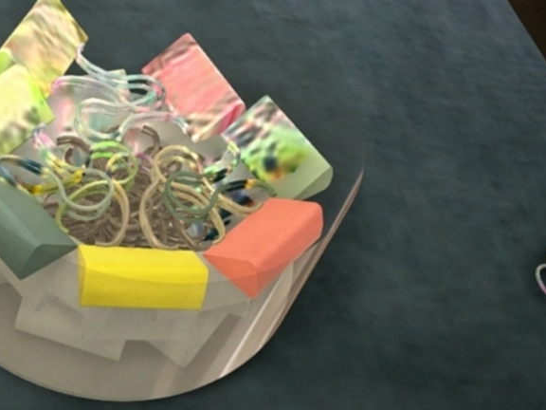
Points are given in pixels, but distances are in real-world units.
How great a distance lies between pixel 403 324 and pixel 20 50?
0.122m

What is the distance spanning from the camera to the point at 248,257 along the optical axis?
0.203 m

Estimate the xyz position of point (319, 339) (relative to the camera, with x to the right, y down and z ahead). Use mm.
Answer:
(12, 35, 248)

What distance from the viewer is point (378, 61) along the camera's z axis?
325mm

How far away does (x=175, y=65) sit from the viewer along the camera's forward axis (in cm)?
23.7

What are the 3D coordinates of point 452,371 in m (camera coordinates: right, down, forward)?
(0.048, 0.044, 0.255)

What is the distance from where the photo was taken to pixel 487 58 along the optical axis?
34.5cm

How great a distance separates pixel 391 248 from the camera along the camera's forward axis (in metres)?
0.275

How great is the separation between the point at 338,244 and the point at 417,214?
3.1 centimetres

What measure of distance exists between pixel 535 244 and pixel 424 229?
3.7 cm

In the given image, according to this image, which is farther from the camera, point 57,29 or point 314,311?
point 314,311

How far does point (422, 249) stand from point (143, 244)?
8.3cm

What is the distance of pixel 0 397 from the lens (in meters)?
0.213

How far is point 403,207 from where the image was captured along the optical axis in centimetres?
28.7

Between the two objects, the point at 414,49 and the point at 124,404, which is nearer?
the point at 124,404

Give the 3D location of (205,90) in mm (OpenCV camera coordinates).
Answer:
(-17, -28, 233)

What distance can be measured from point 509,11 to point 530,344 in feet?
0.493

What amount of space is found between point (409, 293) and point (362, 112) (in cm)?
6.8

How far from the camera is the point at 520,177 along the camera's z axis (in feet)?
1.019

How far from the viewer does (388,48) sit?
1.086 feet

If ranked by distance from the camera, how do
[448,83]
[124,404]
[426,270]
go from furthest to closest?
1. [448,83]
2. [426,270]
3. [124,404]

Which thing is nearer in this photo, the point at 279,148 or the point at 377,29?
the point at 279,148

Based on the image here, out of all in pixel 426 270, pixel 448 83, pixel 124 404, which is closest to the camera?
pixel 124 404
